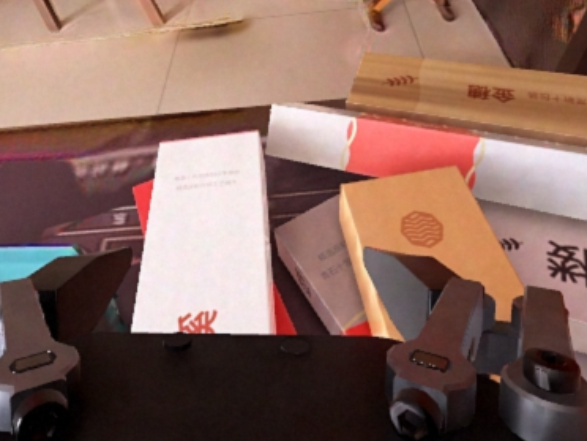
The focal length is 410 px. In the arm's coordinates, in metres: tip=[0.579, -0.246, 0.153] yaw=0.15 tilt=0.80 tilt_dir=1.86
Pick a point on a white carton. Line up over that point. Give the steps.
White carton: pixel (207, 272)
Going straight down, the gripper lands at: (280, 353)
Gap right in the picture ≈ -0.044 m
Gap up in the picture ≈ 0.042 m
Picture right, in the arm's axes = (cos(yaw), sin(yaw)) = (cos(0.15), sin(0.15)) = (0.989, 0.149)
Picture up, in the arm's axes = (-sin(yaw), cos(yaw)) = (-0.149, 0.989)
Move = gap right × picture right + gap up × picture up = -0.044 × (0.989, 0.149) + 0.042 × (-0.149, 0.989) = (-0.050, 0.035) m
Target = tip + move = (0.579, -0.246) + (-0.050, 0.035) = (0.529, -0.211) m
Distance to move = √((-0.050)² + 0.035²) = 0.061 m
Already lined up (within 0.02 m)? 0.061 ≥ 0.02, so no
